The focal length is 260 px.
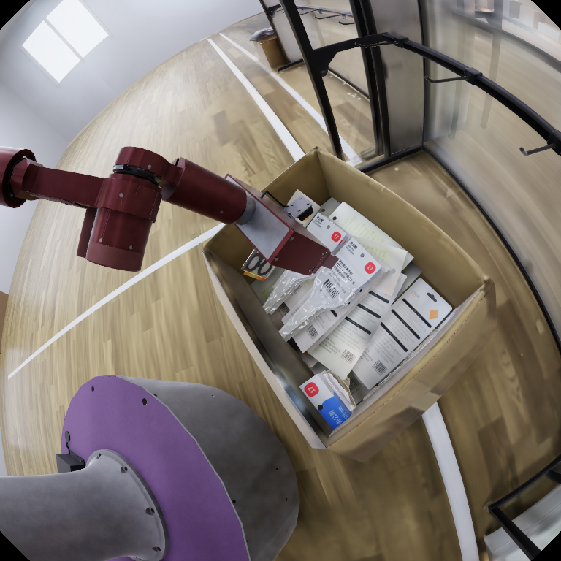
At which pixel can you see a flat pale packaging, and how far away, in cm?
[388, 253], 43.0 cm

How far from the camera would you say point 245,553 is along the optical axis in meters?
0.215

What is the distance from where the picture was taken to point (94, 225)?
0.567 feet

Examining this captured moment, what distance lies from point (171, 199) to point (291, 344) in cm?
37.4

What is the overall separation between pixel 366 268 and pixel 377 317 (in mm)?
87

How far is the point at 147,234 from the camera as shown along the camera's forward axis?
0.201 meters

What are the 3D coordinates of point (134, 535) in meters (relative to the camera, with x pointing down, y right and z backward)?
(0.408, -0.233, -0.220)

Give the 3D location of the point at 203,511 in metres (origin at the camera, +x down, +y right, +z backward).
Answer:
(0.335, -0.112, -0.258)

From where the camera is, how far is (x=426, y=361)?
0.264m

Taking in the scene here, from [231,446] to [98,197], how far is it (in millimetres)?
392

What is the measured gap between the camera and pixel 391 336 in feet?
1.401

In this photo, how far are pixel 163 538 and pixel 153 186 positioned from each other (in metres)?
0.511

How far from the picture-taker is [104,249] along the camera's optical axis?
17.1cm

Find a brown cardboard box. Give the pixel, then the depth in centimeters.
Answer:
(386, 410), 27.3 centimeters

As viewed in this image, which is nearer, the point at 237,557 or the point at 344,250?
the point at 237,557

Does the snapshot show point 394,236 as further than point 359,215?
No

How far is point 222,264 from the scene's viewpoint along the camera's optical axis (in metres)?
0.462

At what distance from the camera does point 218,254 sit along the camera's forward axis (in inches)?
18.66

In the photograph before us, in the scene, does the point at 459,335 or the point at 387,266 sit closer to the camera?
the point at 459,335
